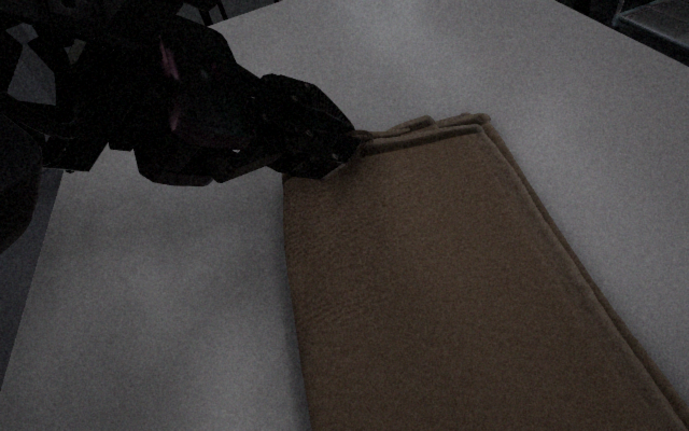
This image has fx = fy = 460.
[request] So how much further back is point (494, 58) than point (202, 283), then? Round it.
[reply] roughly 13 cm
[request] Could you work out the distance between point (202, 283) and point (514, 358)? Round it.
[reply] roughly 22 cm
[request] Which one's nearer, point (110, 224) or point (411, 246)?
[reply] point (411, 246)
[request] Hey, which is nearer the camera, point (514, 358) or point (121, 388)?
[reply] point (514, 358)
